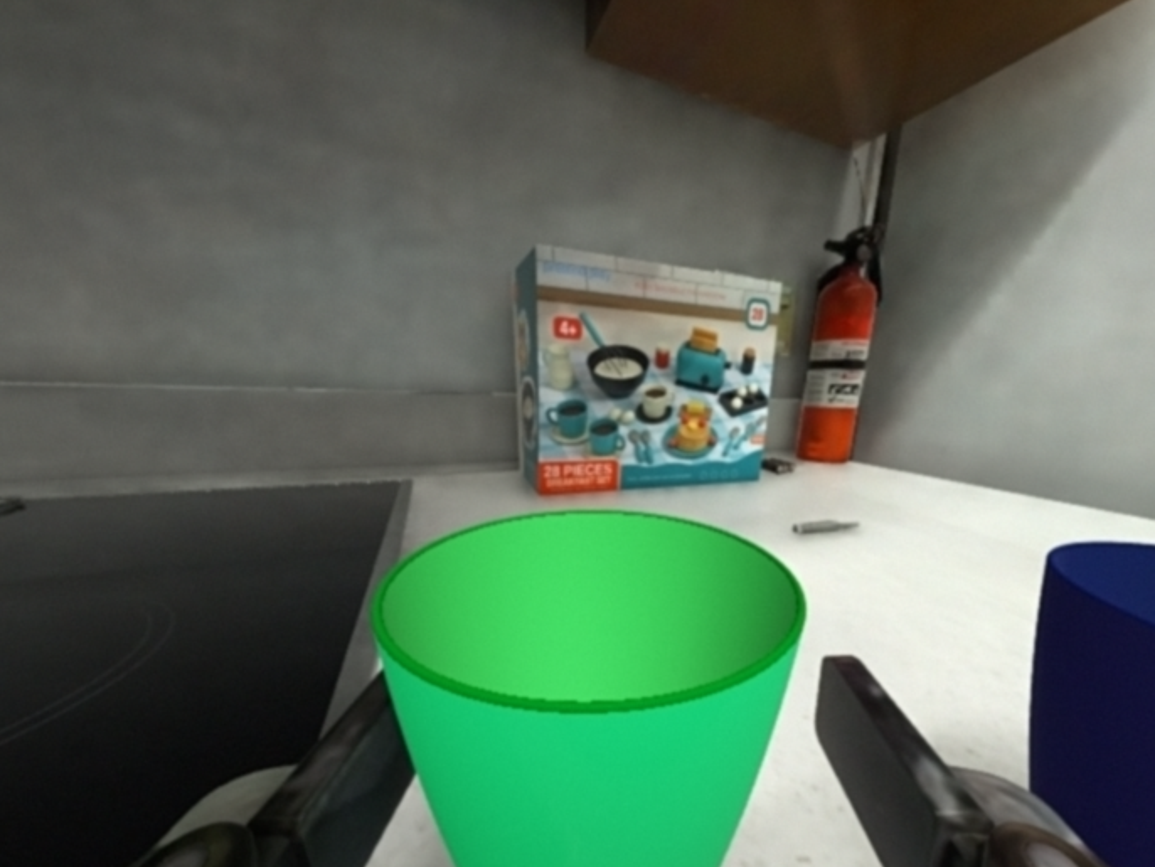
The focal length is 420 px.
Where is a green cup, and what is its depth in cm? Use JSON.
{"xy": [564, 729], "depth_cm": 4.8}
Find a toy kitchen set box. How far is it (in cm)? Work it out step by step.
Position in the image: (647, 418)
Edge pixels: (515, 367), (769, 396)
Size in pixels = √((769 − 515)² + (396 − 367)²) = 256 px
Actual size ≈ 30.3 cm
Depth = focal length × actual size ÷ size in pixels = 420 × 30.3 ÷ 256 = 49.7 cm
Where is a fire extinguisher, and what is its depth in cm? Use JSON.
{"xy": [822, 425], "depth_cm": 69.1}
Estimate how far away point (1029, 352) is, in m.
0.56
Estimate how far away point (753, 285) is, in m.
0.47
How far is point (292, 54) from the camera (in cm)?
41.1
